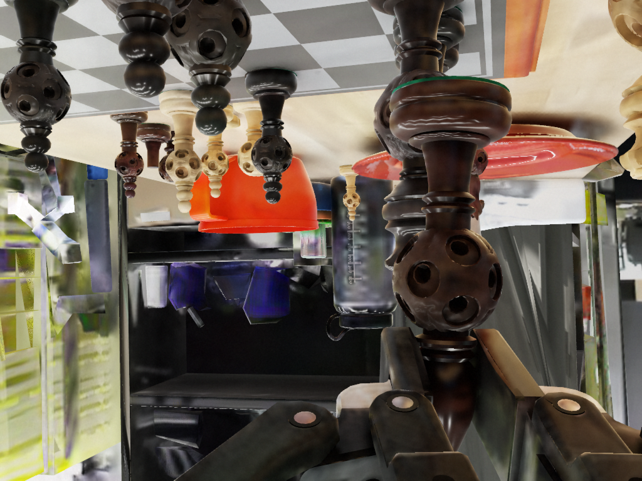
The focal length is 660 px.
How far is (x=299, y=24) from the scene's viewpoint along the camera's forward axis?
0.28 metres

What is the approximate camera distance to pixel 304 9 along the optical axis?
262mm

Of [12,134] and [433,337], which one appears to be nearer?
[433,337]

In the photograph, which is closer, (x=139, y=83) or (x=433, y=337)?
(x=139, y=83)

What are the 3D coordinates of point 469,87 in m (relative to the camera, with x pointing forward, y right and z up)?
(0.148, 0.033, 0.034)

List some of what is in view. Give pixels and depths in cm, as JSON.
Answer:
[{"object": "dark pawn", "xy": [146, 42], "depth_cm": 12.1}]

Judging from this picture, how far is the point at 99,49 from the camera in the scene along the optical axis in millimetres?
304

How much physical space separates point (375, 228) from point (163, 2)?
0.78m

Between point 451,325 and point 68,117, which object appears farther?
point 68,117

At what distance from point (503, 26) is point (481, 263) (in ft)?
0.57

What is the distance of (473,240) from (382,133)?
0.256 feet

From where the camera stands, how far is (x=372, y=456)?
0.12 meters

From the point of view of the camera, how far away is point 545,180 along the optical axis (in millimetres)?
1010

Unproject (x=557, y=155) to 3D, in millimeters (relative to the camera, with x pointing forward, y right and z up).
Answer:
(699, 250, 90)

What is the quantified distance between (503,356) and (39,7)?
18.1 cm

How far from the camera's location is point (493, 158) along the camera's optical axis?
75.2 cm

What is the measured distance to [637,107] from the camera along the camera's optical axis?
175mm

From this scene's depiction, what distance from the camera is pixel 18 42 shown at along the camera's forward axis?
0.22m
